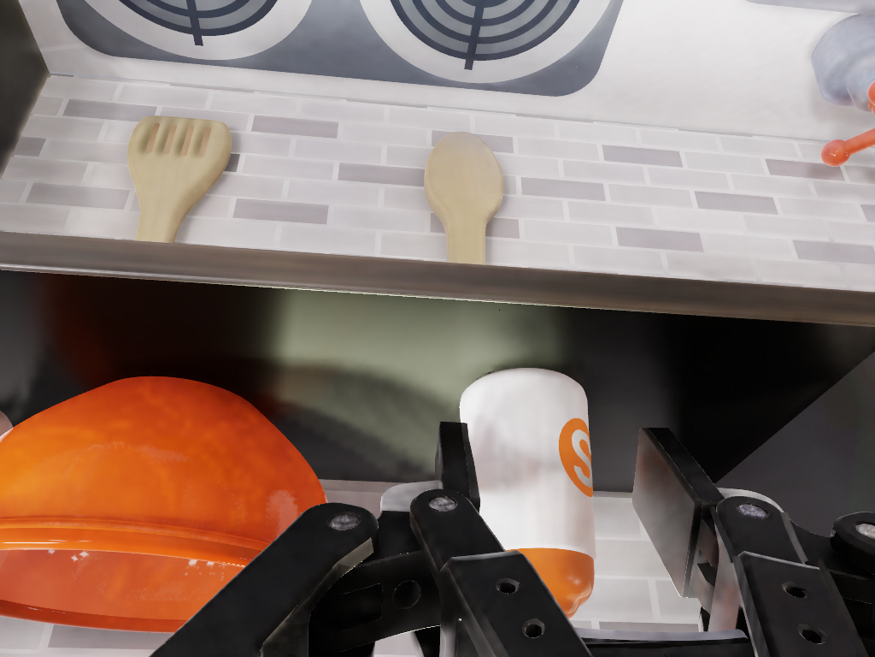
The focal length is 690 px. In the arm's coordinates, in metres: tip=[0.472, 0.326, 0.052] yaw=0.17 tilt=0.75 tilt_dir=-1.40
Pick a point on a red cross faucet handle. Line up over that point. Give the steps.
Red cross faucet handle: pixel (836, 150)
Where the gripper would land: (541, 370)
Gap right in the image ≈ 0.153 m
Gap up in the image ≈ -0.058 m, after correcting for the viewing angle (in raw pixels, the point is above the landing spot)
Image right, in the arm's axes = (cos(yaw), sin(yaw)) = (cos(0.17), sin(0.17)) = (0.986, 0.169)
Image up, in the arm's axes = (-sin(yaw), cos(yaw)) = (-0.169, 0.986)
Move = gap right * image right + gap up * image up = 0.153 * (0.986, 0.169) + (-0.058) * (-0.169, 0.986) = (0.161, -0.031) m
Goal = tip + move = (0.472, 0.326) + (0.161, -0.031) = (0.633, 0.295) m
Length of the move = sqrt(0.161^2 + (-0.031)^2) = 0.164 m
Lined up already (within 0.02 m)? 0.164 >= 0.02, so no
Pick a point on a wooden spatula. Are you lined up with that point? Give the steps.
Wooden spatula: pixel (454, 168)
Where the gripper would land: (541, 370)
Gap right in the image ≈ -0.018 m
Gap up in the image ≈ -0.084 m, after correcting for the viewing angle (in raw pixels, the point is above the landing spot)
Image right, in the arm's axes = (cos(yaw), sin(yaw)) = (cos(0.17), sin(0.17)) = (0.986, 0.169)
Image up, in the arm's axes = (-sin(yaw), cos(yaw)) = (-0.169, 0.986)
Move = gap right * image right + gap up * image up = -0.018 * (0.986, 0.169) + (-0.084) * (-0.169, 0.986) = (-0.004, -0.086) m
Goal = tip + move = (0.472, 0.326) + (-0.004, -0.086) = (0.468, 0.240) m
Length of the move = sqrt((-0.004)^2 + (-0.086)^2) = 0.086 m
Lined up (within 0.02 m)? 0.086 >= 0.02, so no
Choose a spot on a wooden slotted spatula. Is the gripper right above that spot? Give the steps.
Wooden slotted spatula: pixel (197, 160)
Where the gripper would land: (541, 370)
Gap right in the image ≈ -0.138 m
Gap up in the image ≈ -0.075 m, after correcting for the viewing angle (in raw pixels, the point is above the landing spot)
Image right, in the arm's axes = (cos(yaw), sin(yaw)) = (cos(0.17), sin(0.17)) = (0.986, 0.169)
Image up, in the arm's axes = (-sin(yaw), cos(yaw)) = (-0.169, 0.986)
Move = gap right * image right + gap up * image up = -0.138 * (0.986, 0.169) + (-0.075) * (-0.169, 0.986) = (-0.123, -0.097) m
Goal = tip + move = (0.472, 0.326) + (-0.123, -0.097) = (0.349, 0.229) m
Length of the move = sqrt((-0.123)^2 + (-0.097)^2) = 0.157 m
Lined up (within 0.02 m)? 0.157 >= 0.02, so no
